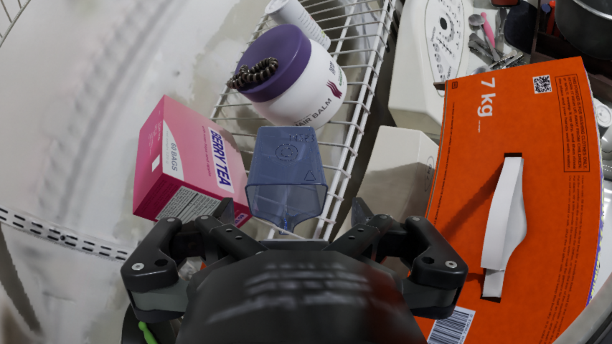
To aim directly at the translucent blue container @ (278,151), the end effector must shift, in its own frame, up.
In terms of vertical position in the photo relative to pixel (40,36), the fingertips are further down.
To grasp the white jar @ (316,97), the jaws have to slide right.
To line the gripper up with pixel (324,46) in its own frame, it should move 0.04 metres right and 0.15 metres up.
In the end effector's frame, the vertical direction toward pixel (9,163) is up.
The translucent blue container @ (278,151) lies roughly 0.05 metres from the fingertips.
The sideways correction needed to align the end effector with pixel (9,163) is 0.42 metres left.
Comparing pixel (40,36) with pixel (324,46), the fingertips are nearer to pixel (324,46).
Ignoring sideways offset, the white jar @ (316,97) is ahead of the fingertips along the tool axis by 0.07 metres.
